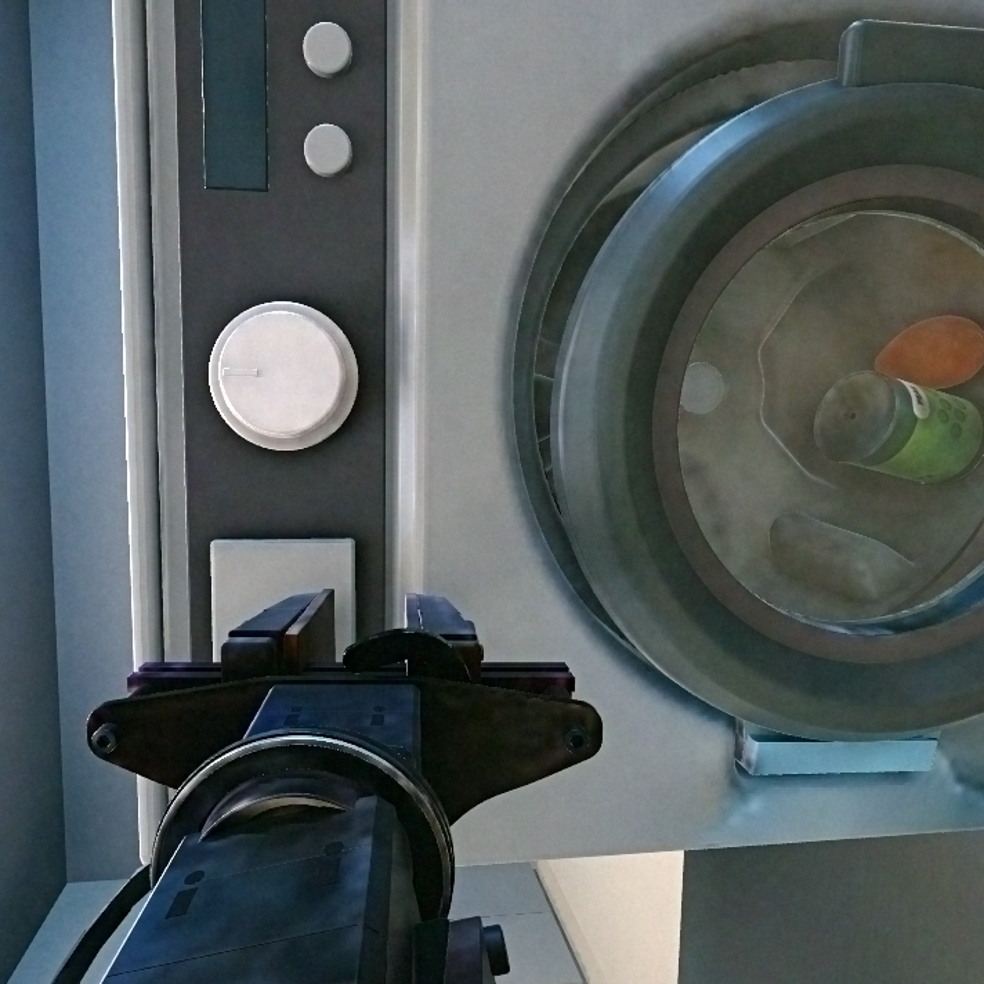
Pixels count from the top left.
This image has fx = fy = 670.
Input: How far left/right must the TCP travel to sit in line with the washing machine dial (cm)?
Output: 2.6 centimetres to the left
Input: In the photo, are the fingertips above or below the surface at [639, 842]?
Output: Above
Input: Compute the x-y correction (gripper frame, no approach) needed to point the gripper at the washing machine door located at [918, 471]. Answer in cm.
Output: 19.6 centimetres to the right, 4.2 centimetres up
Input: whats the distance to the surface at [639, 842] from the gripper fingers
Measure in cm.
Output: Approximately 14.2 centimetres
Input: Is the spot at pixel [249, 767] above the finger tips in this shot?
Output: No
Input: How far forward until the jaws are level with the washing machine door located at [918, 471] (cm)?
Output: Approximately 5.1 centimetres
